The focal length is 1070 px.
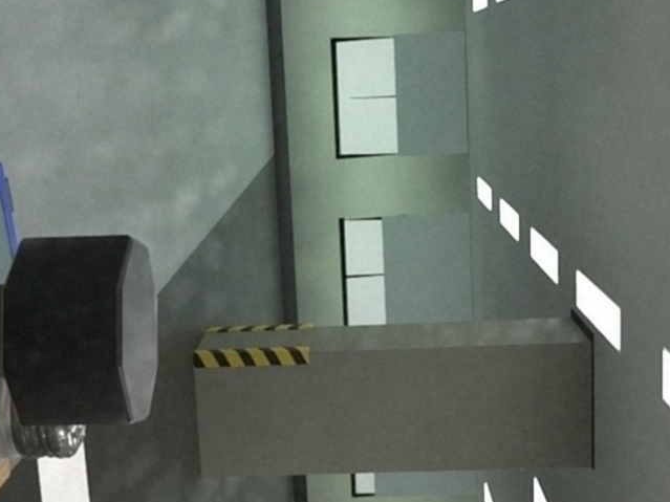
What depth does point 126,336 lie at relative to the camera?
173mm

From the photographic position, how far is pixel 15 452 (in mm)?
380

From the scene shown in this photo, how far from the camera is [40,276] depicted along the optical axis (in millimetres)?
173

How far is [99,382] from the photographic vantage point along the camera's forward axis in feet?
0.563

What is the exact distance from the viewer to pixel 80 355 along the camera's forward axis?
170 mm

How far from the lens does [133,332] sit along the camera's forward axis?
17.9 cm

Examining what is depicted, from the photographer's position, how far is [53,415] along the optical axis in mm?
176

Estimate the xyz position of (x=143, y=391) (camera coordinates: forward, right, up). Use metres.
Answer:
(0.186, -0.034, -0.025)

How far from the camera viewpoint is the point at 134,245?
0.597 ft

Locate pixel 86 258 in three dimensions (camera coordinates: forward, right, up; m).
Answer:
(0.177, -0.041, -0.001)

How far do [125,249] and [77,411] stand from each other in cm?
2.8

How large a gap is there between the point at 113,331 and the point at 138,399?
0.018 m

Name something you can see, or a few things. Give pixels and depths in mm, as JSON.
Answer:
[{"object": "dark grey knob", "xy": [88, 341], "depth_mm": 170}]
